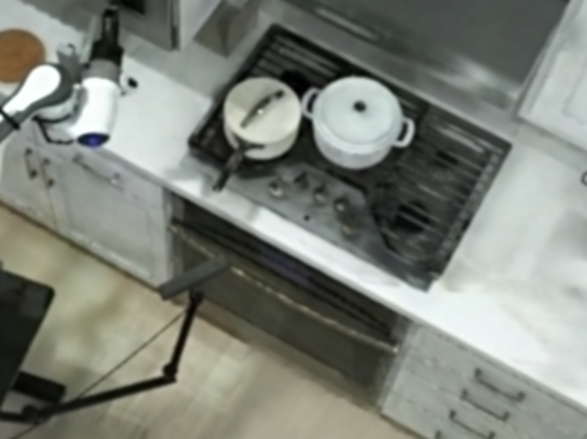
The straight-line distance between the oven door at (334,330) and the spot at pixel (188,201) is 0.58 m.
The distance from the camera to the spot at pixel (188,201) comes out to 3.13 m.
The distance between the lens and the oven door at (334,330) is 3.30 m.
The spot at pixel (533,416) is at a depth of 3.09 m.
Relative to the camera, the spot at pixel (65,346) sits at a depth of 3.81 m.
